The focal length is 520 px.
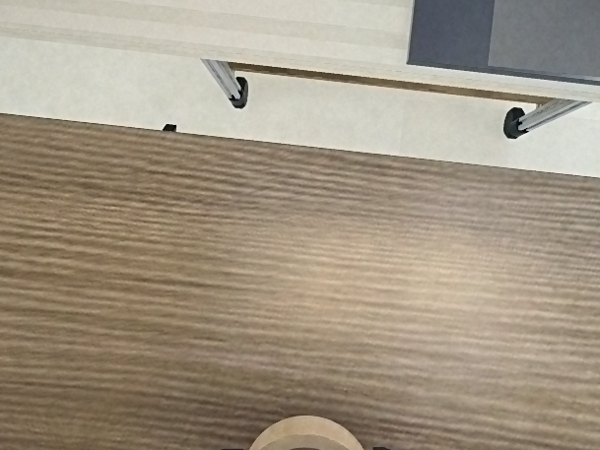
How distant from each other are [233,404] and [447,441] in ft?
0.29

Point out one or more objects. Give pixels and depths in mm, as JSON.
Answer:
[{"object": "ring", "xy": [276, 434], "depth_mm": 158}]

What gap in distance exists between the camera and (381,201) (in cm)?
20.7

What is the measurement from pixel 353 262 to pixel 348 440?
0.232 feet

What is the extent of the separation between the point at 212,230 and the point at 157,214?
0.02m

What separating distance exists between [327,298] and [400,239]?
0.04 m

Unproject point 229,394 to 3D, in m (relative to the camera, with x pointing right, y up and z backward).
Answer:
(-0.028, -0.068, -0.209)

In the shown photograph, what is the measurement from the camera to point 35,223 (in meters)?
0.21

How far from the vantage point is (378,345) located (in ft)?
0.68

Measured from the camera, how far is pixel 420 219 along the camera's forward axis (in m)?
0.21

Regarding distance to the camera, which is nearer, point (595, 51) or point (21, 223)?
point (595, 51)

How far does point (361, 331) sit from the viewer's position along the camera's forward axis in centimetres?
20.7

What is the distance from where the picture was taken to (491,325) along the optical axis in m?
0.20

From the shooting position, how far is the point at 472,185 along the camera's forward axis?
20.5 cm

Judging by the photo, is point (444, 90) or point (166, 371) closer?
point (166, 371)

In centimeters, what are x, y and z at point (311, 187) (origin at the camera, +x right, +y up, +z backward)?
(0.5, 1.5, -20.8)

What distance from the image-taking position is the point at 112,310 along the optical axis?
0.21m

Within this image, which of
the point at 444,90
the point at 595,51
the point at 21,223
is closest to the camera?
the point at 595,51
